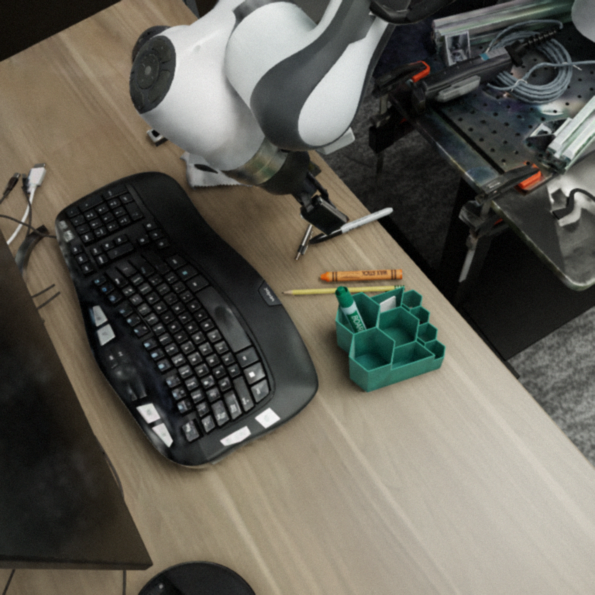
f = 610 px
Can you tell how far the white cable at (x=34, y=176) is from the camera (centimeters)? Digits only.
100.5
Where along the depth axis is the green holder at (x=399, y=328), counting from the camera (centimeters)? Digits only.
84.1
How far back from the lens is the black keyboard at (x=175, y=357) (centimeters)? Digits only.
80.0
Between the green holder at (x=399, y=328) and the orange cylinder at (x=369, y=276), how far is it (centimeters)? Digits only.
8.7
If you measured from the camera, would the spot at pixel (x=584, y=274) or the spot at pixel (x=524, y=378) be closer?
spot at pixel (x=584, y=274)
is the camera less than 200 cm away from the orange cylinder at (x=369, y=276)
Yes.
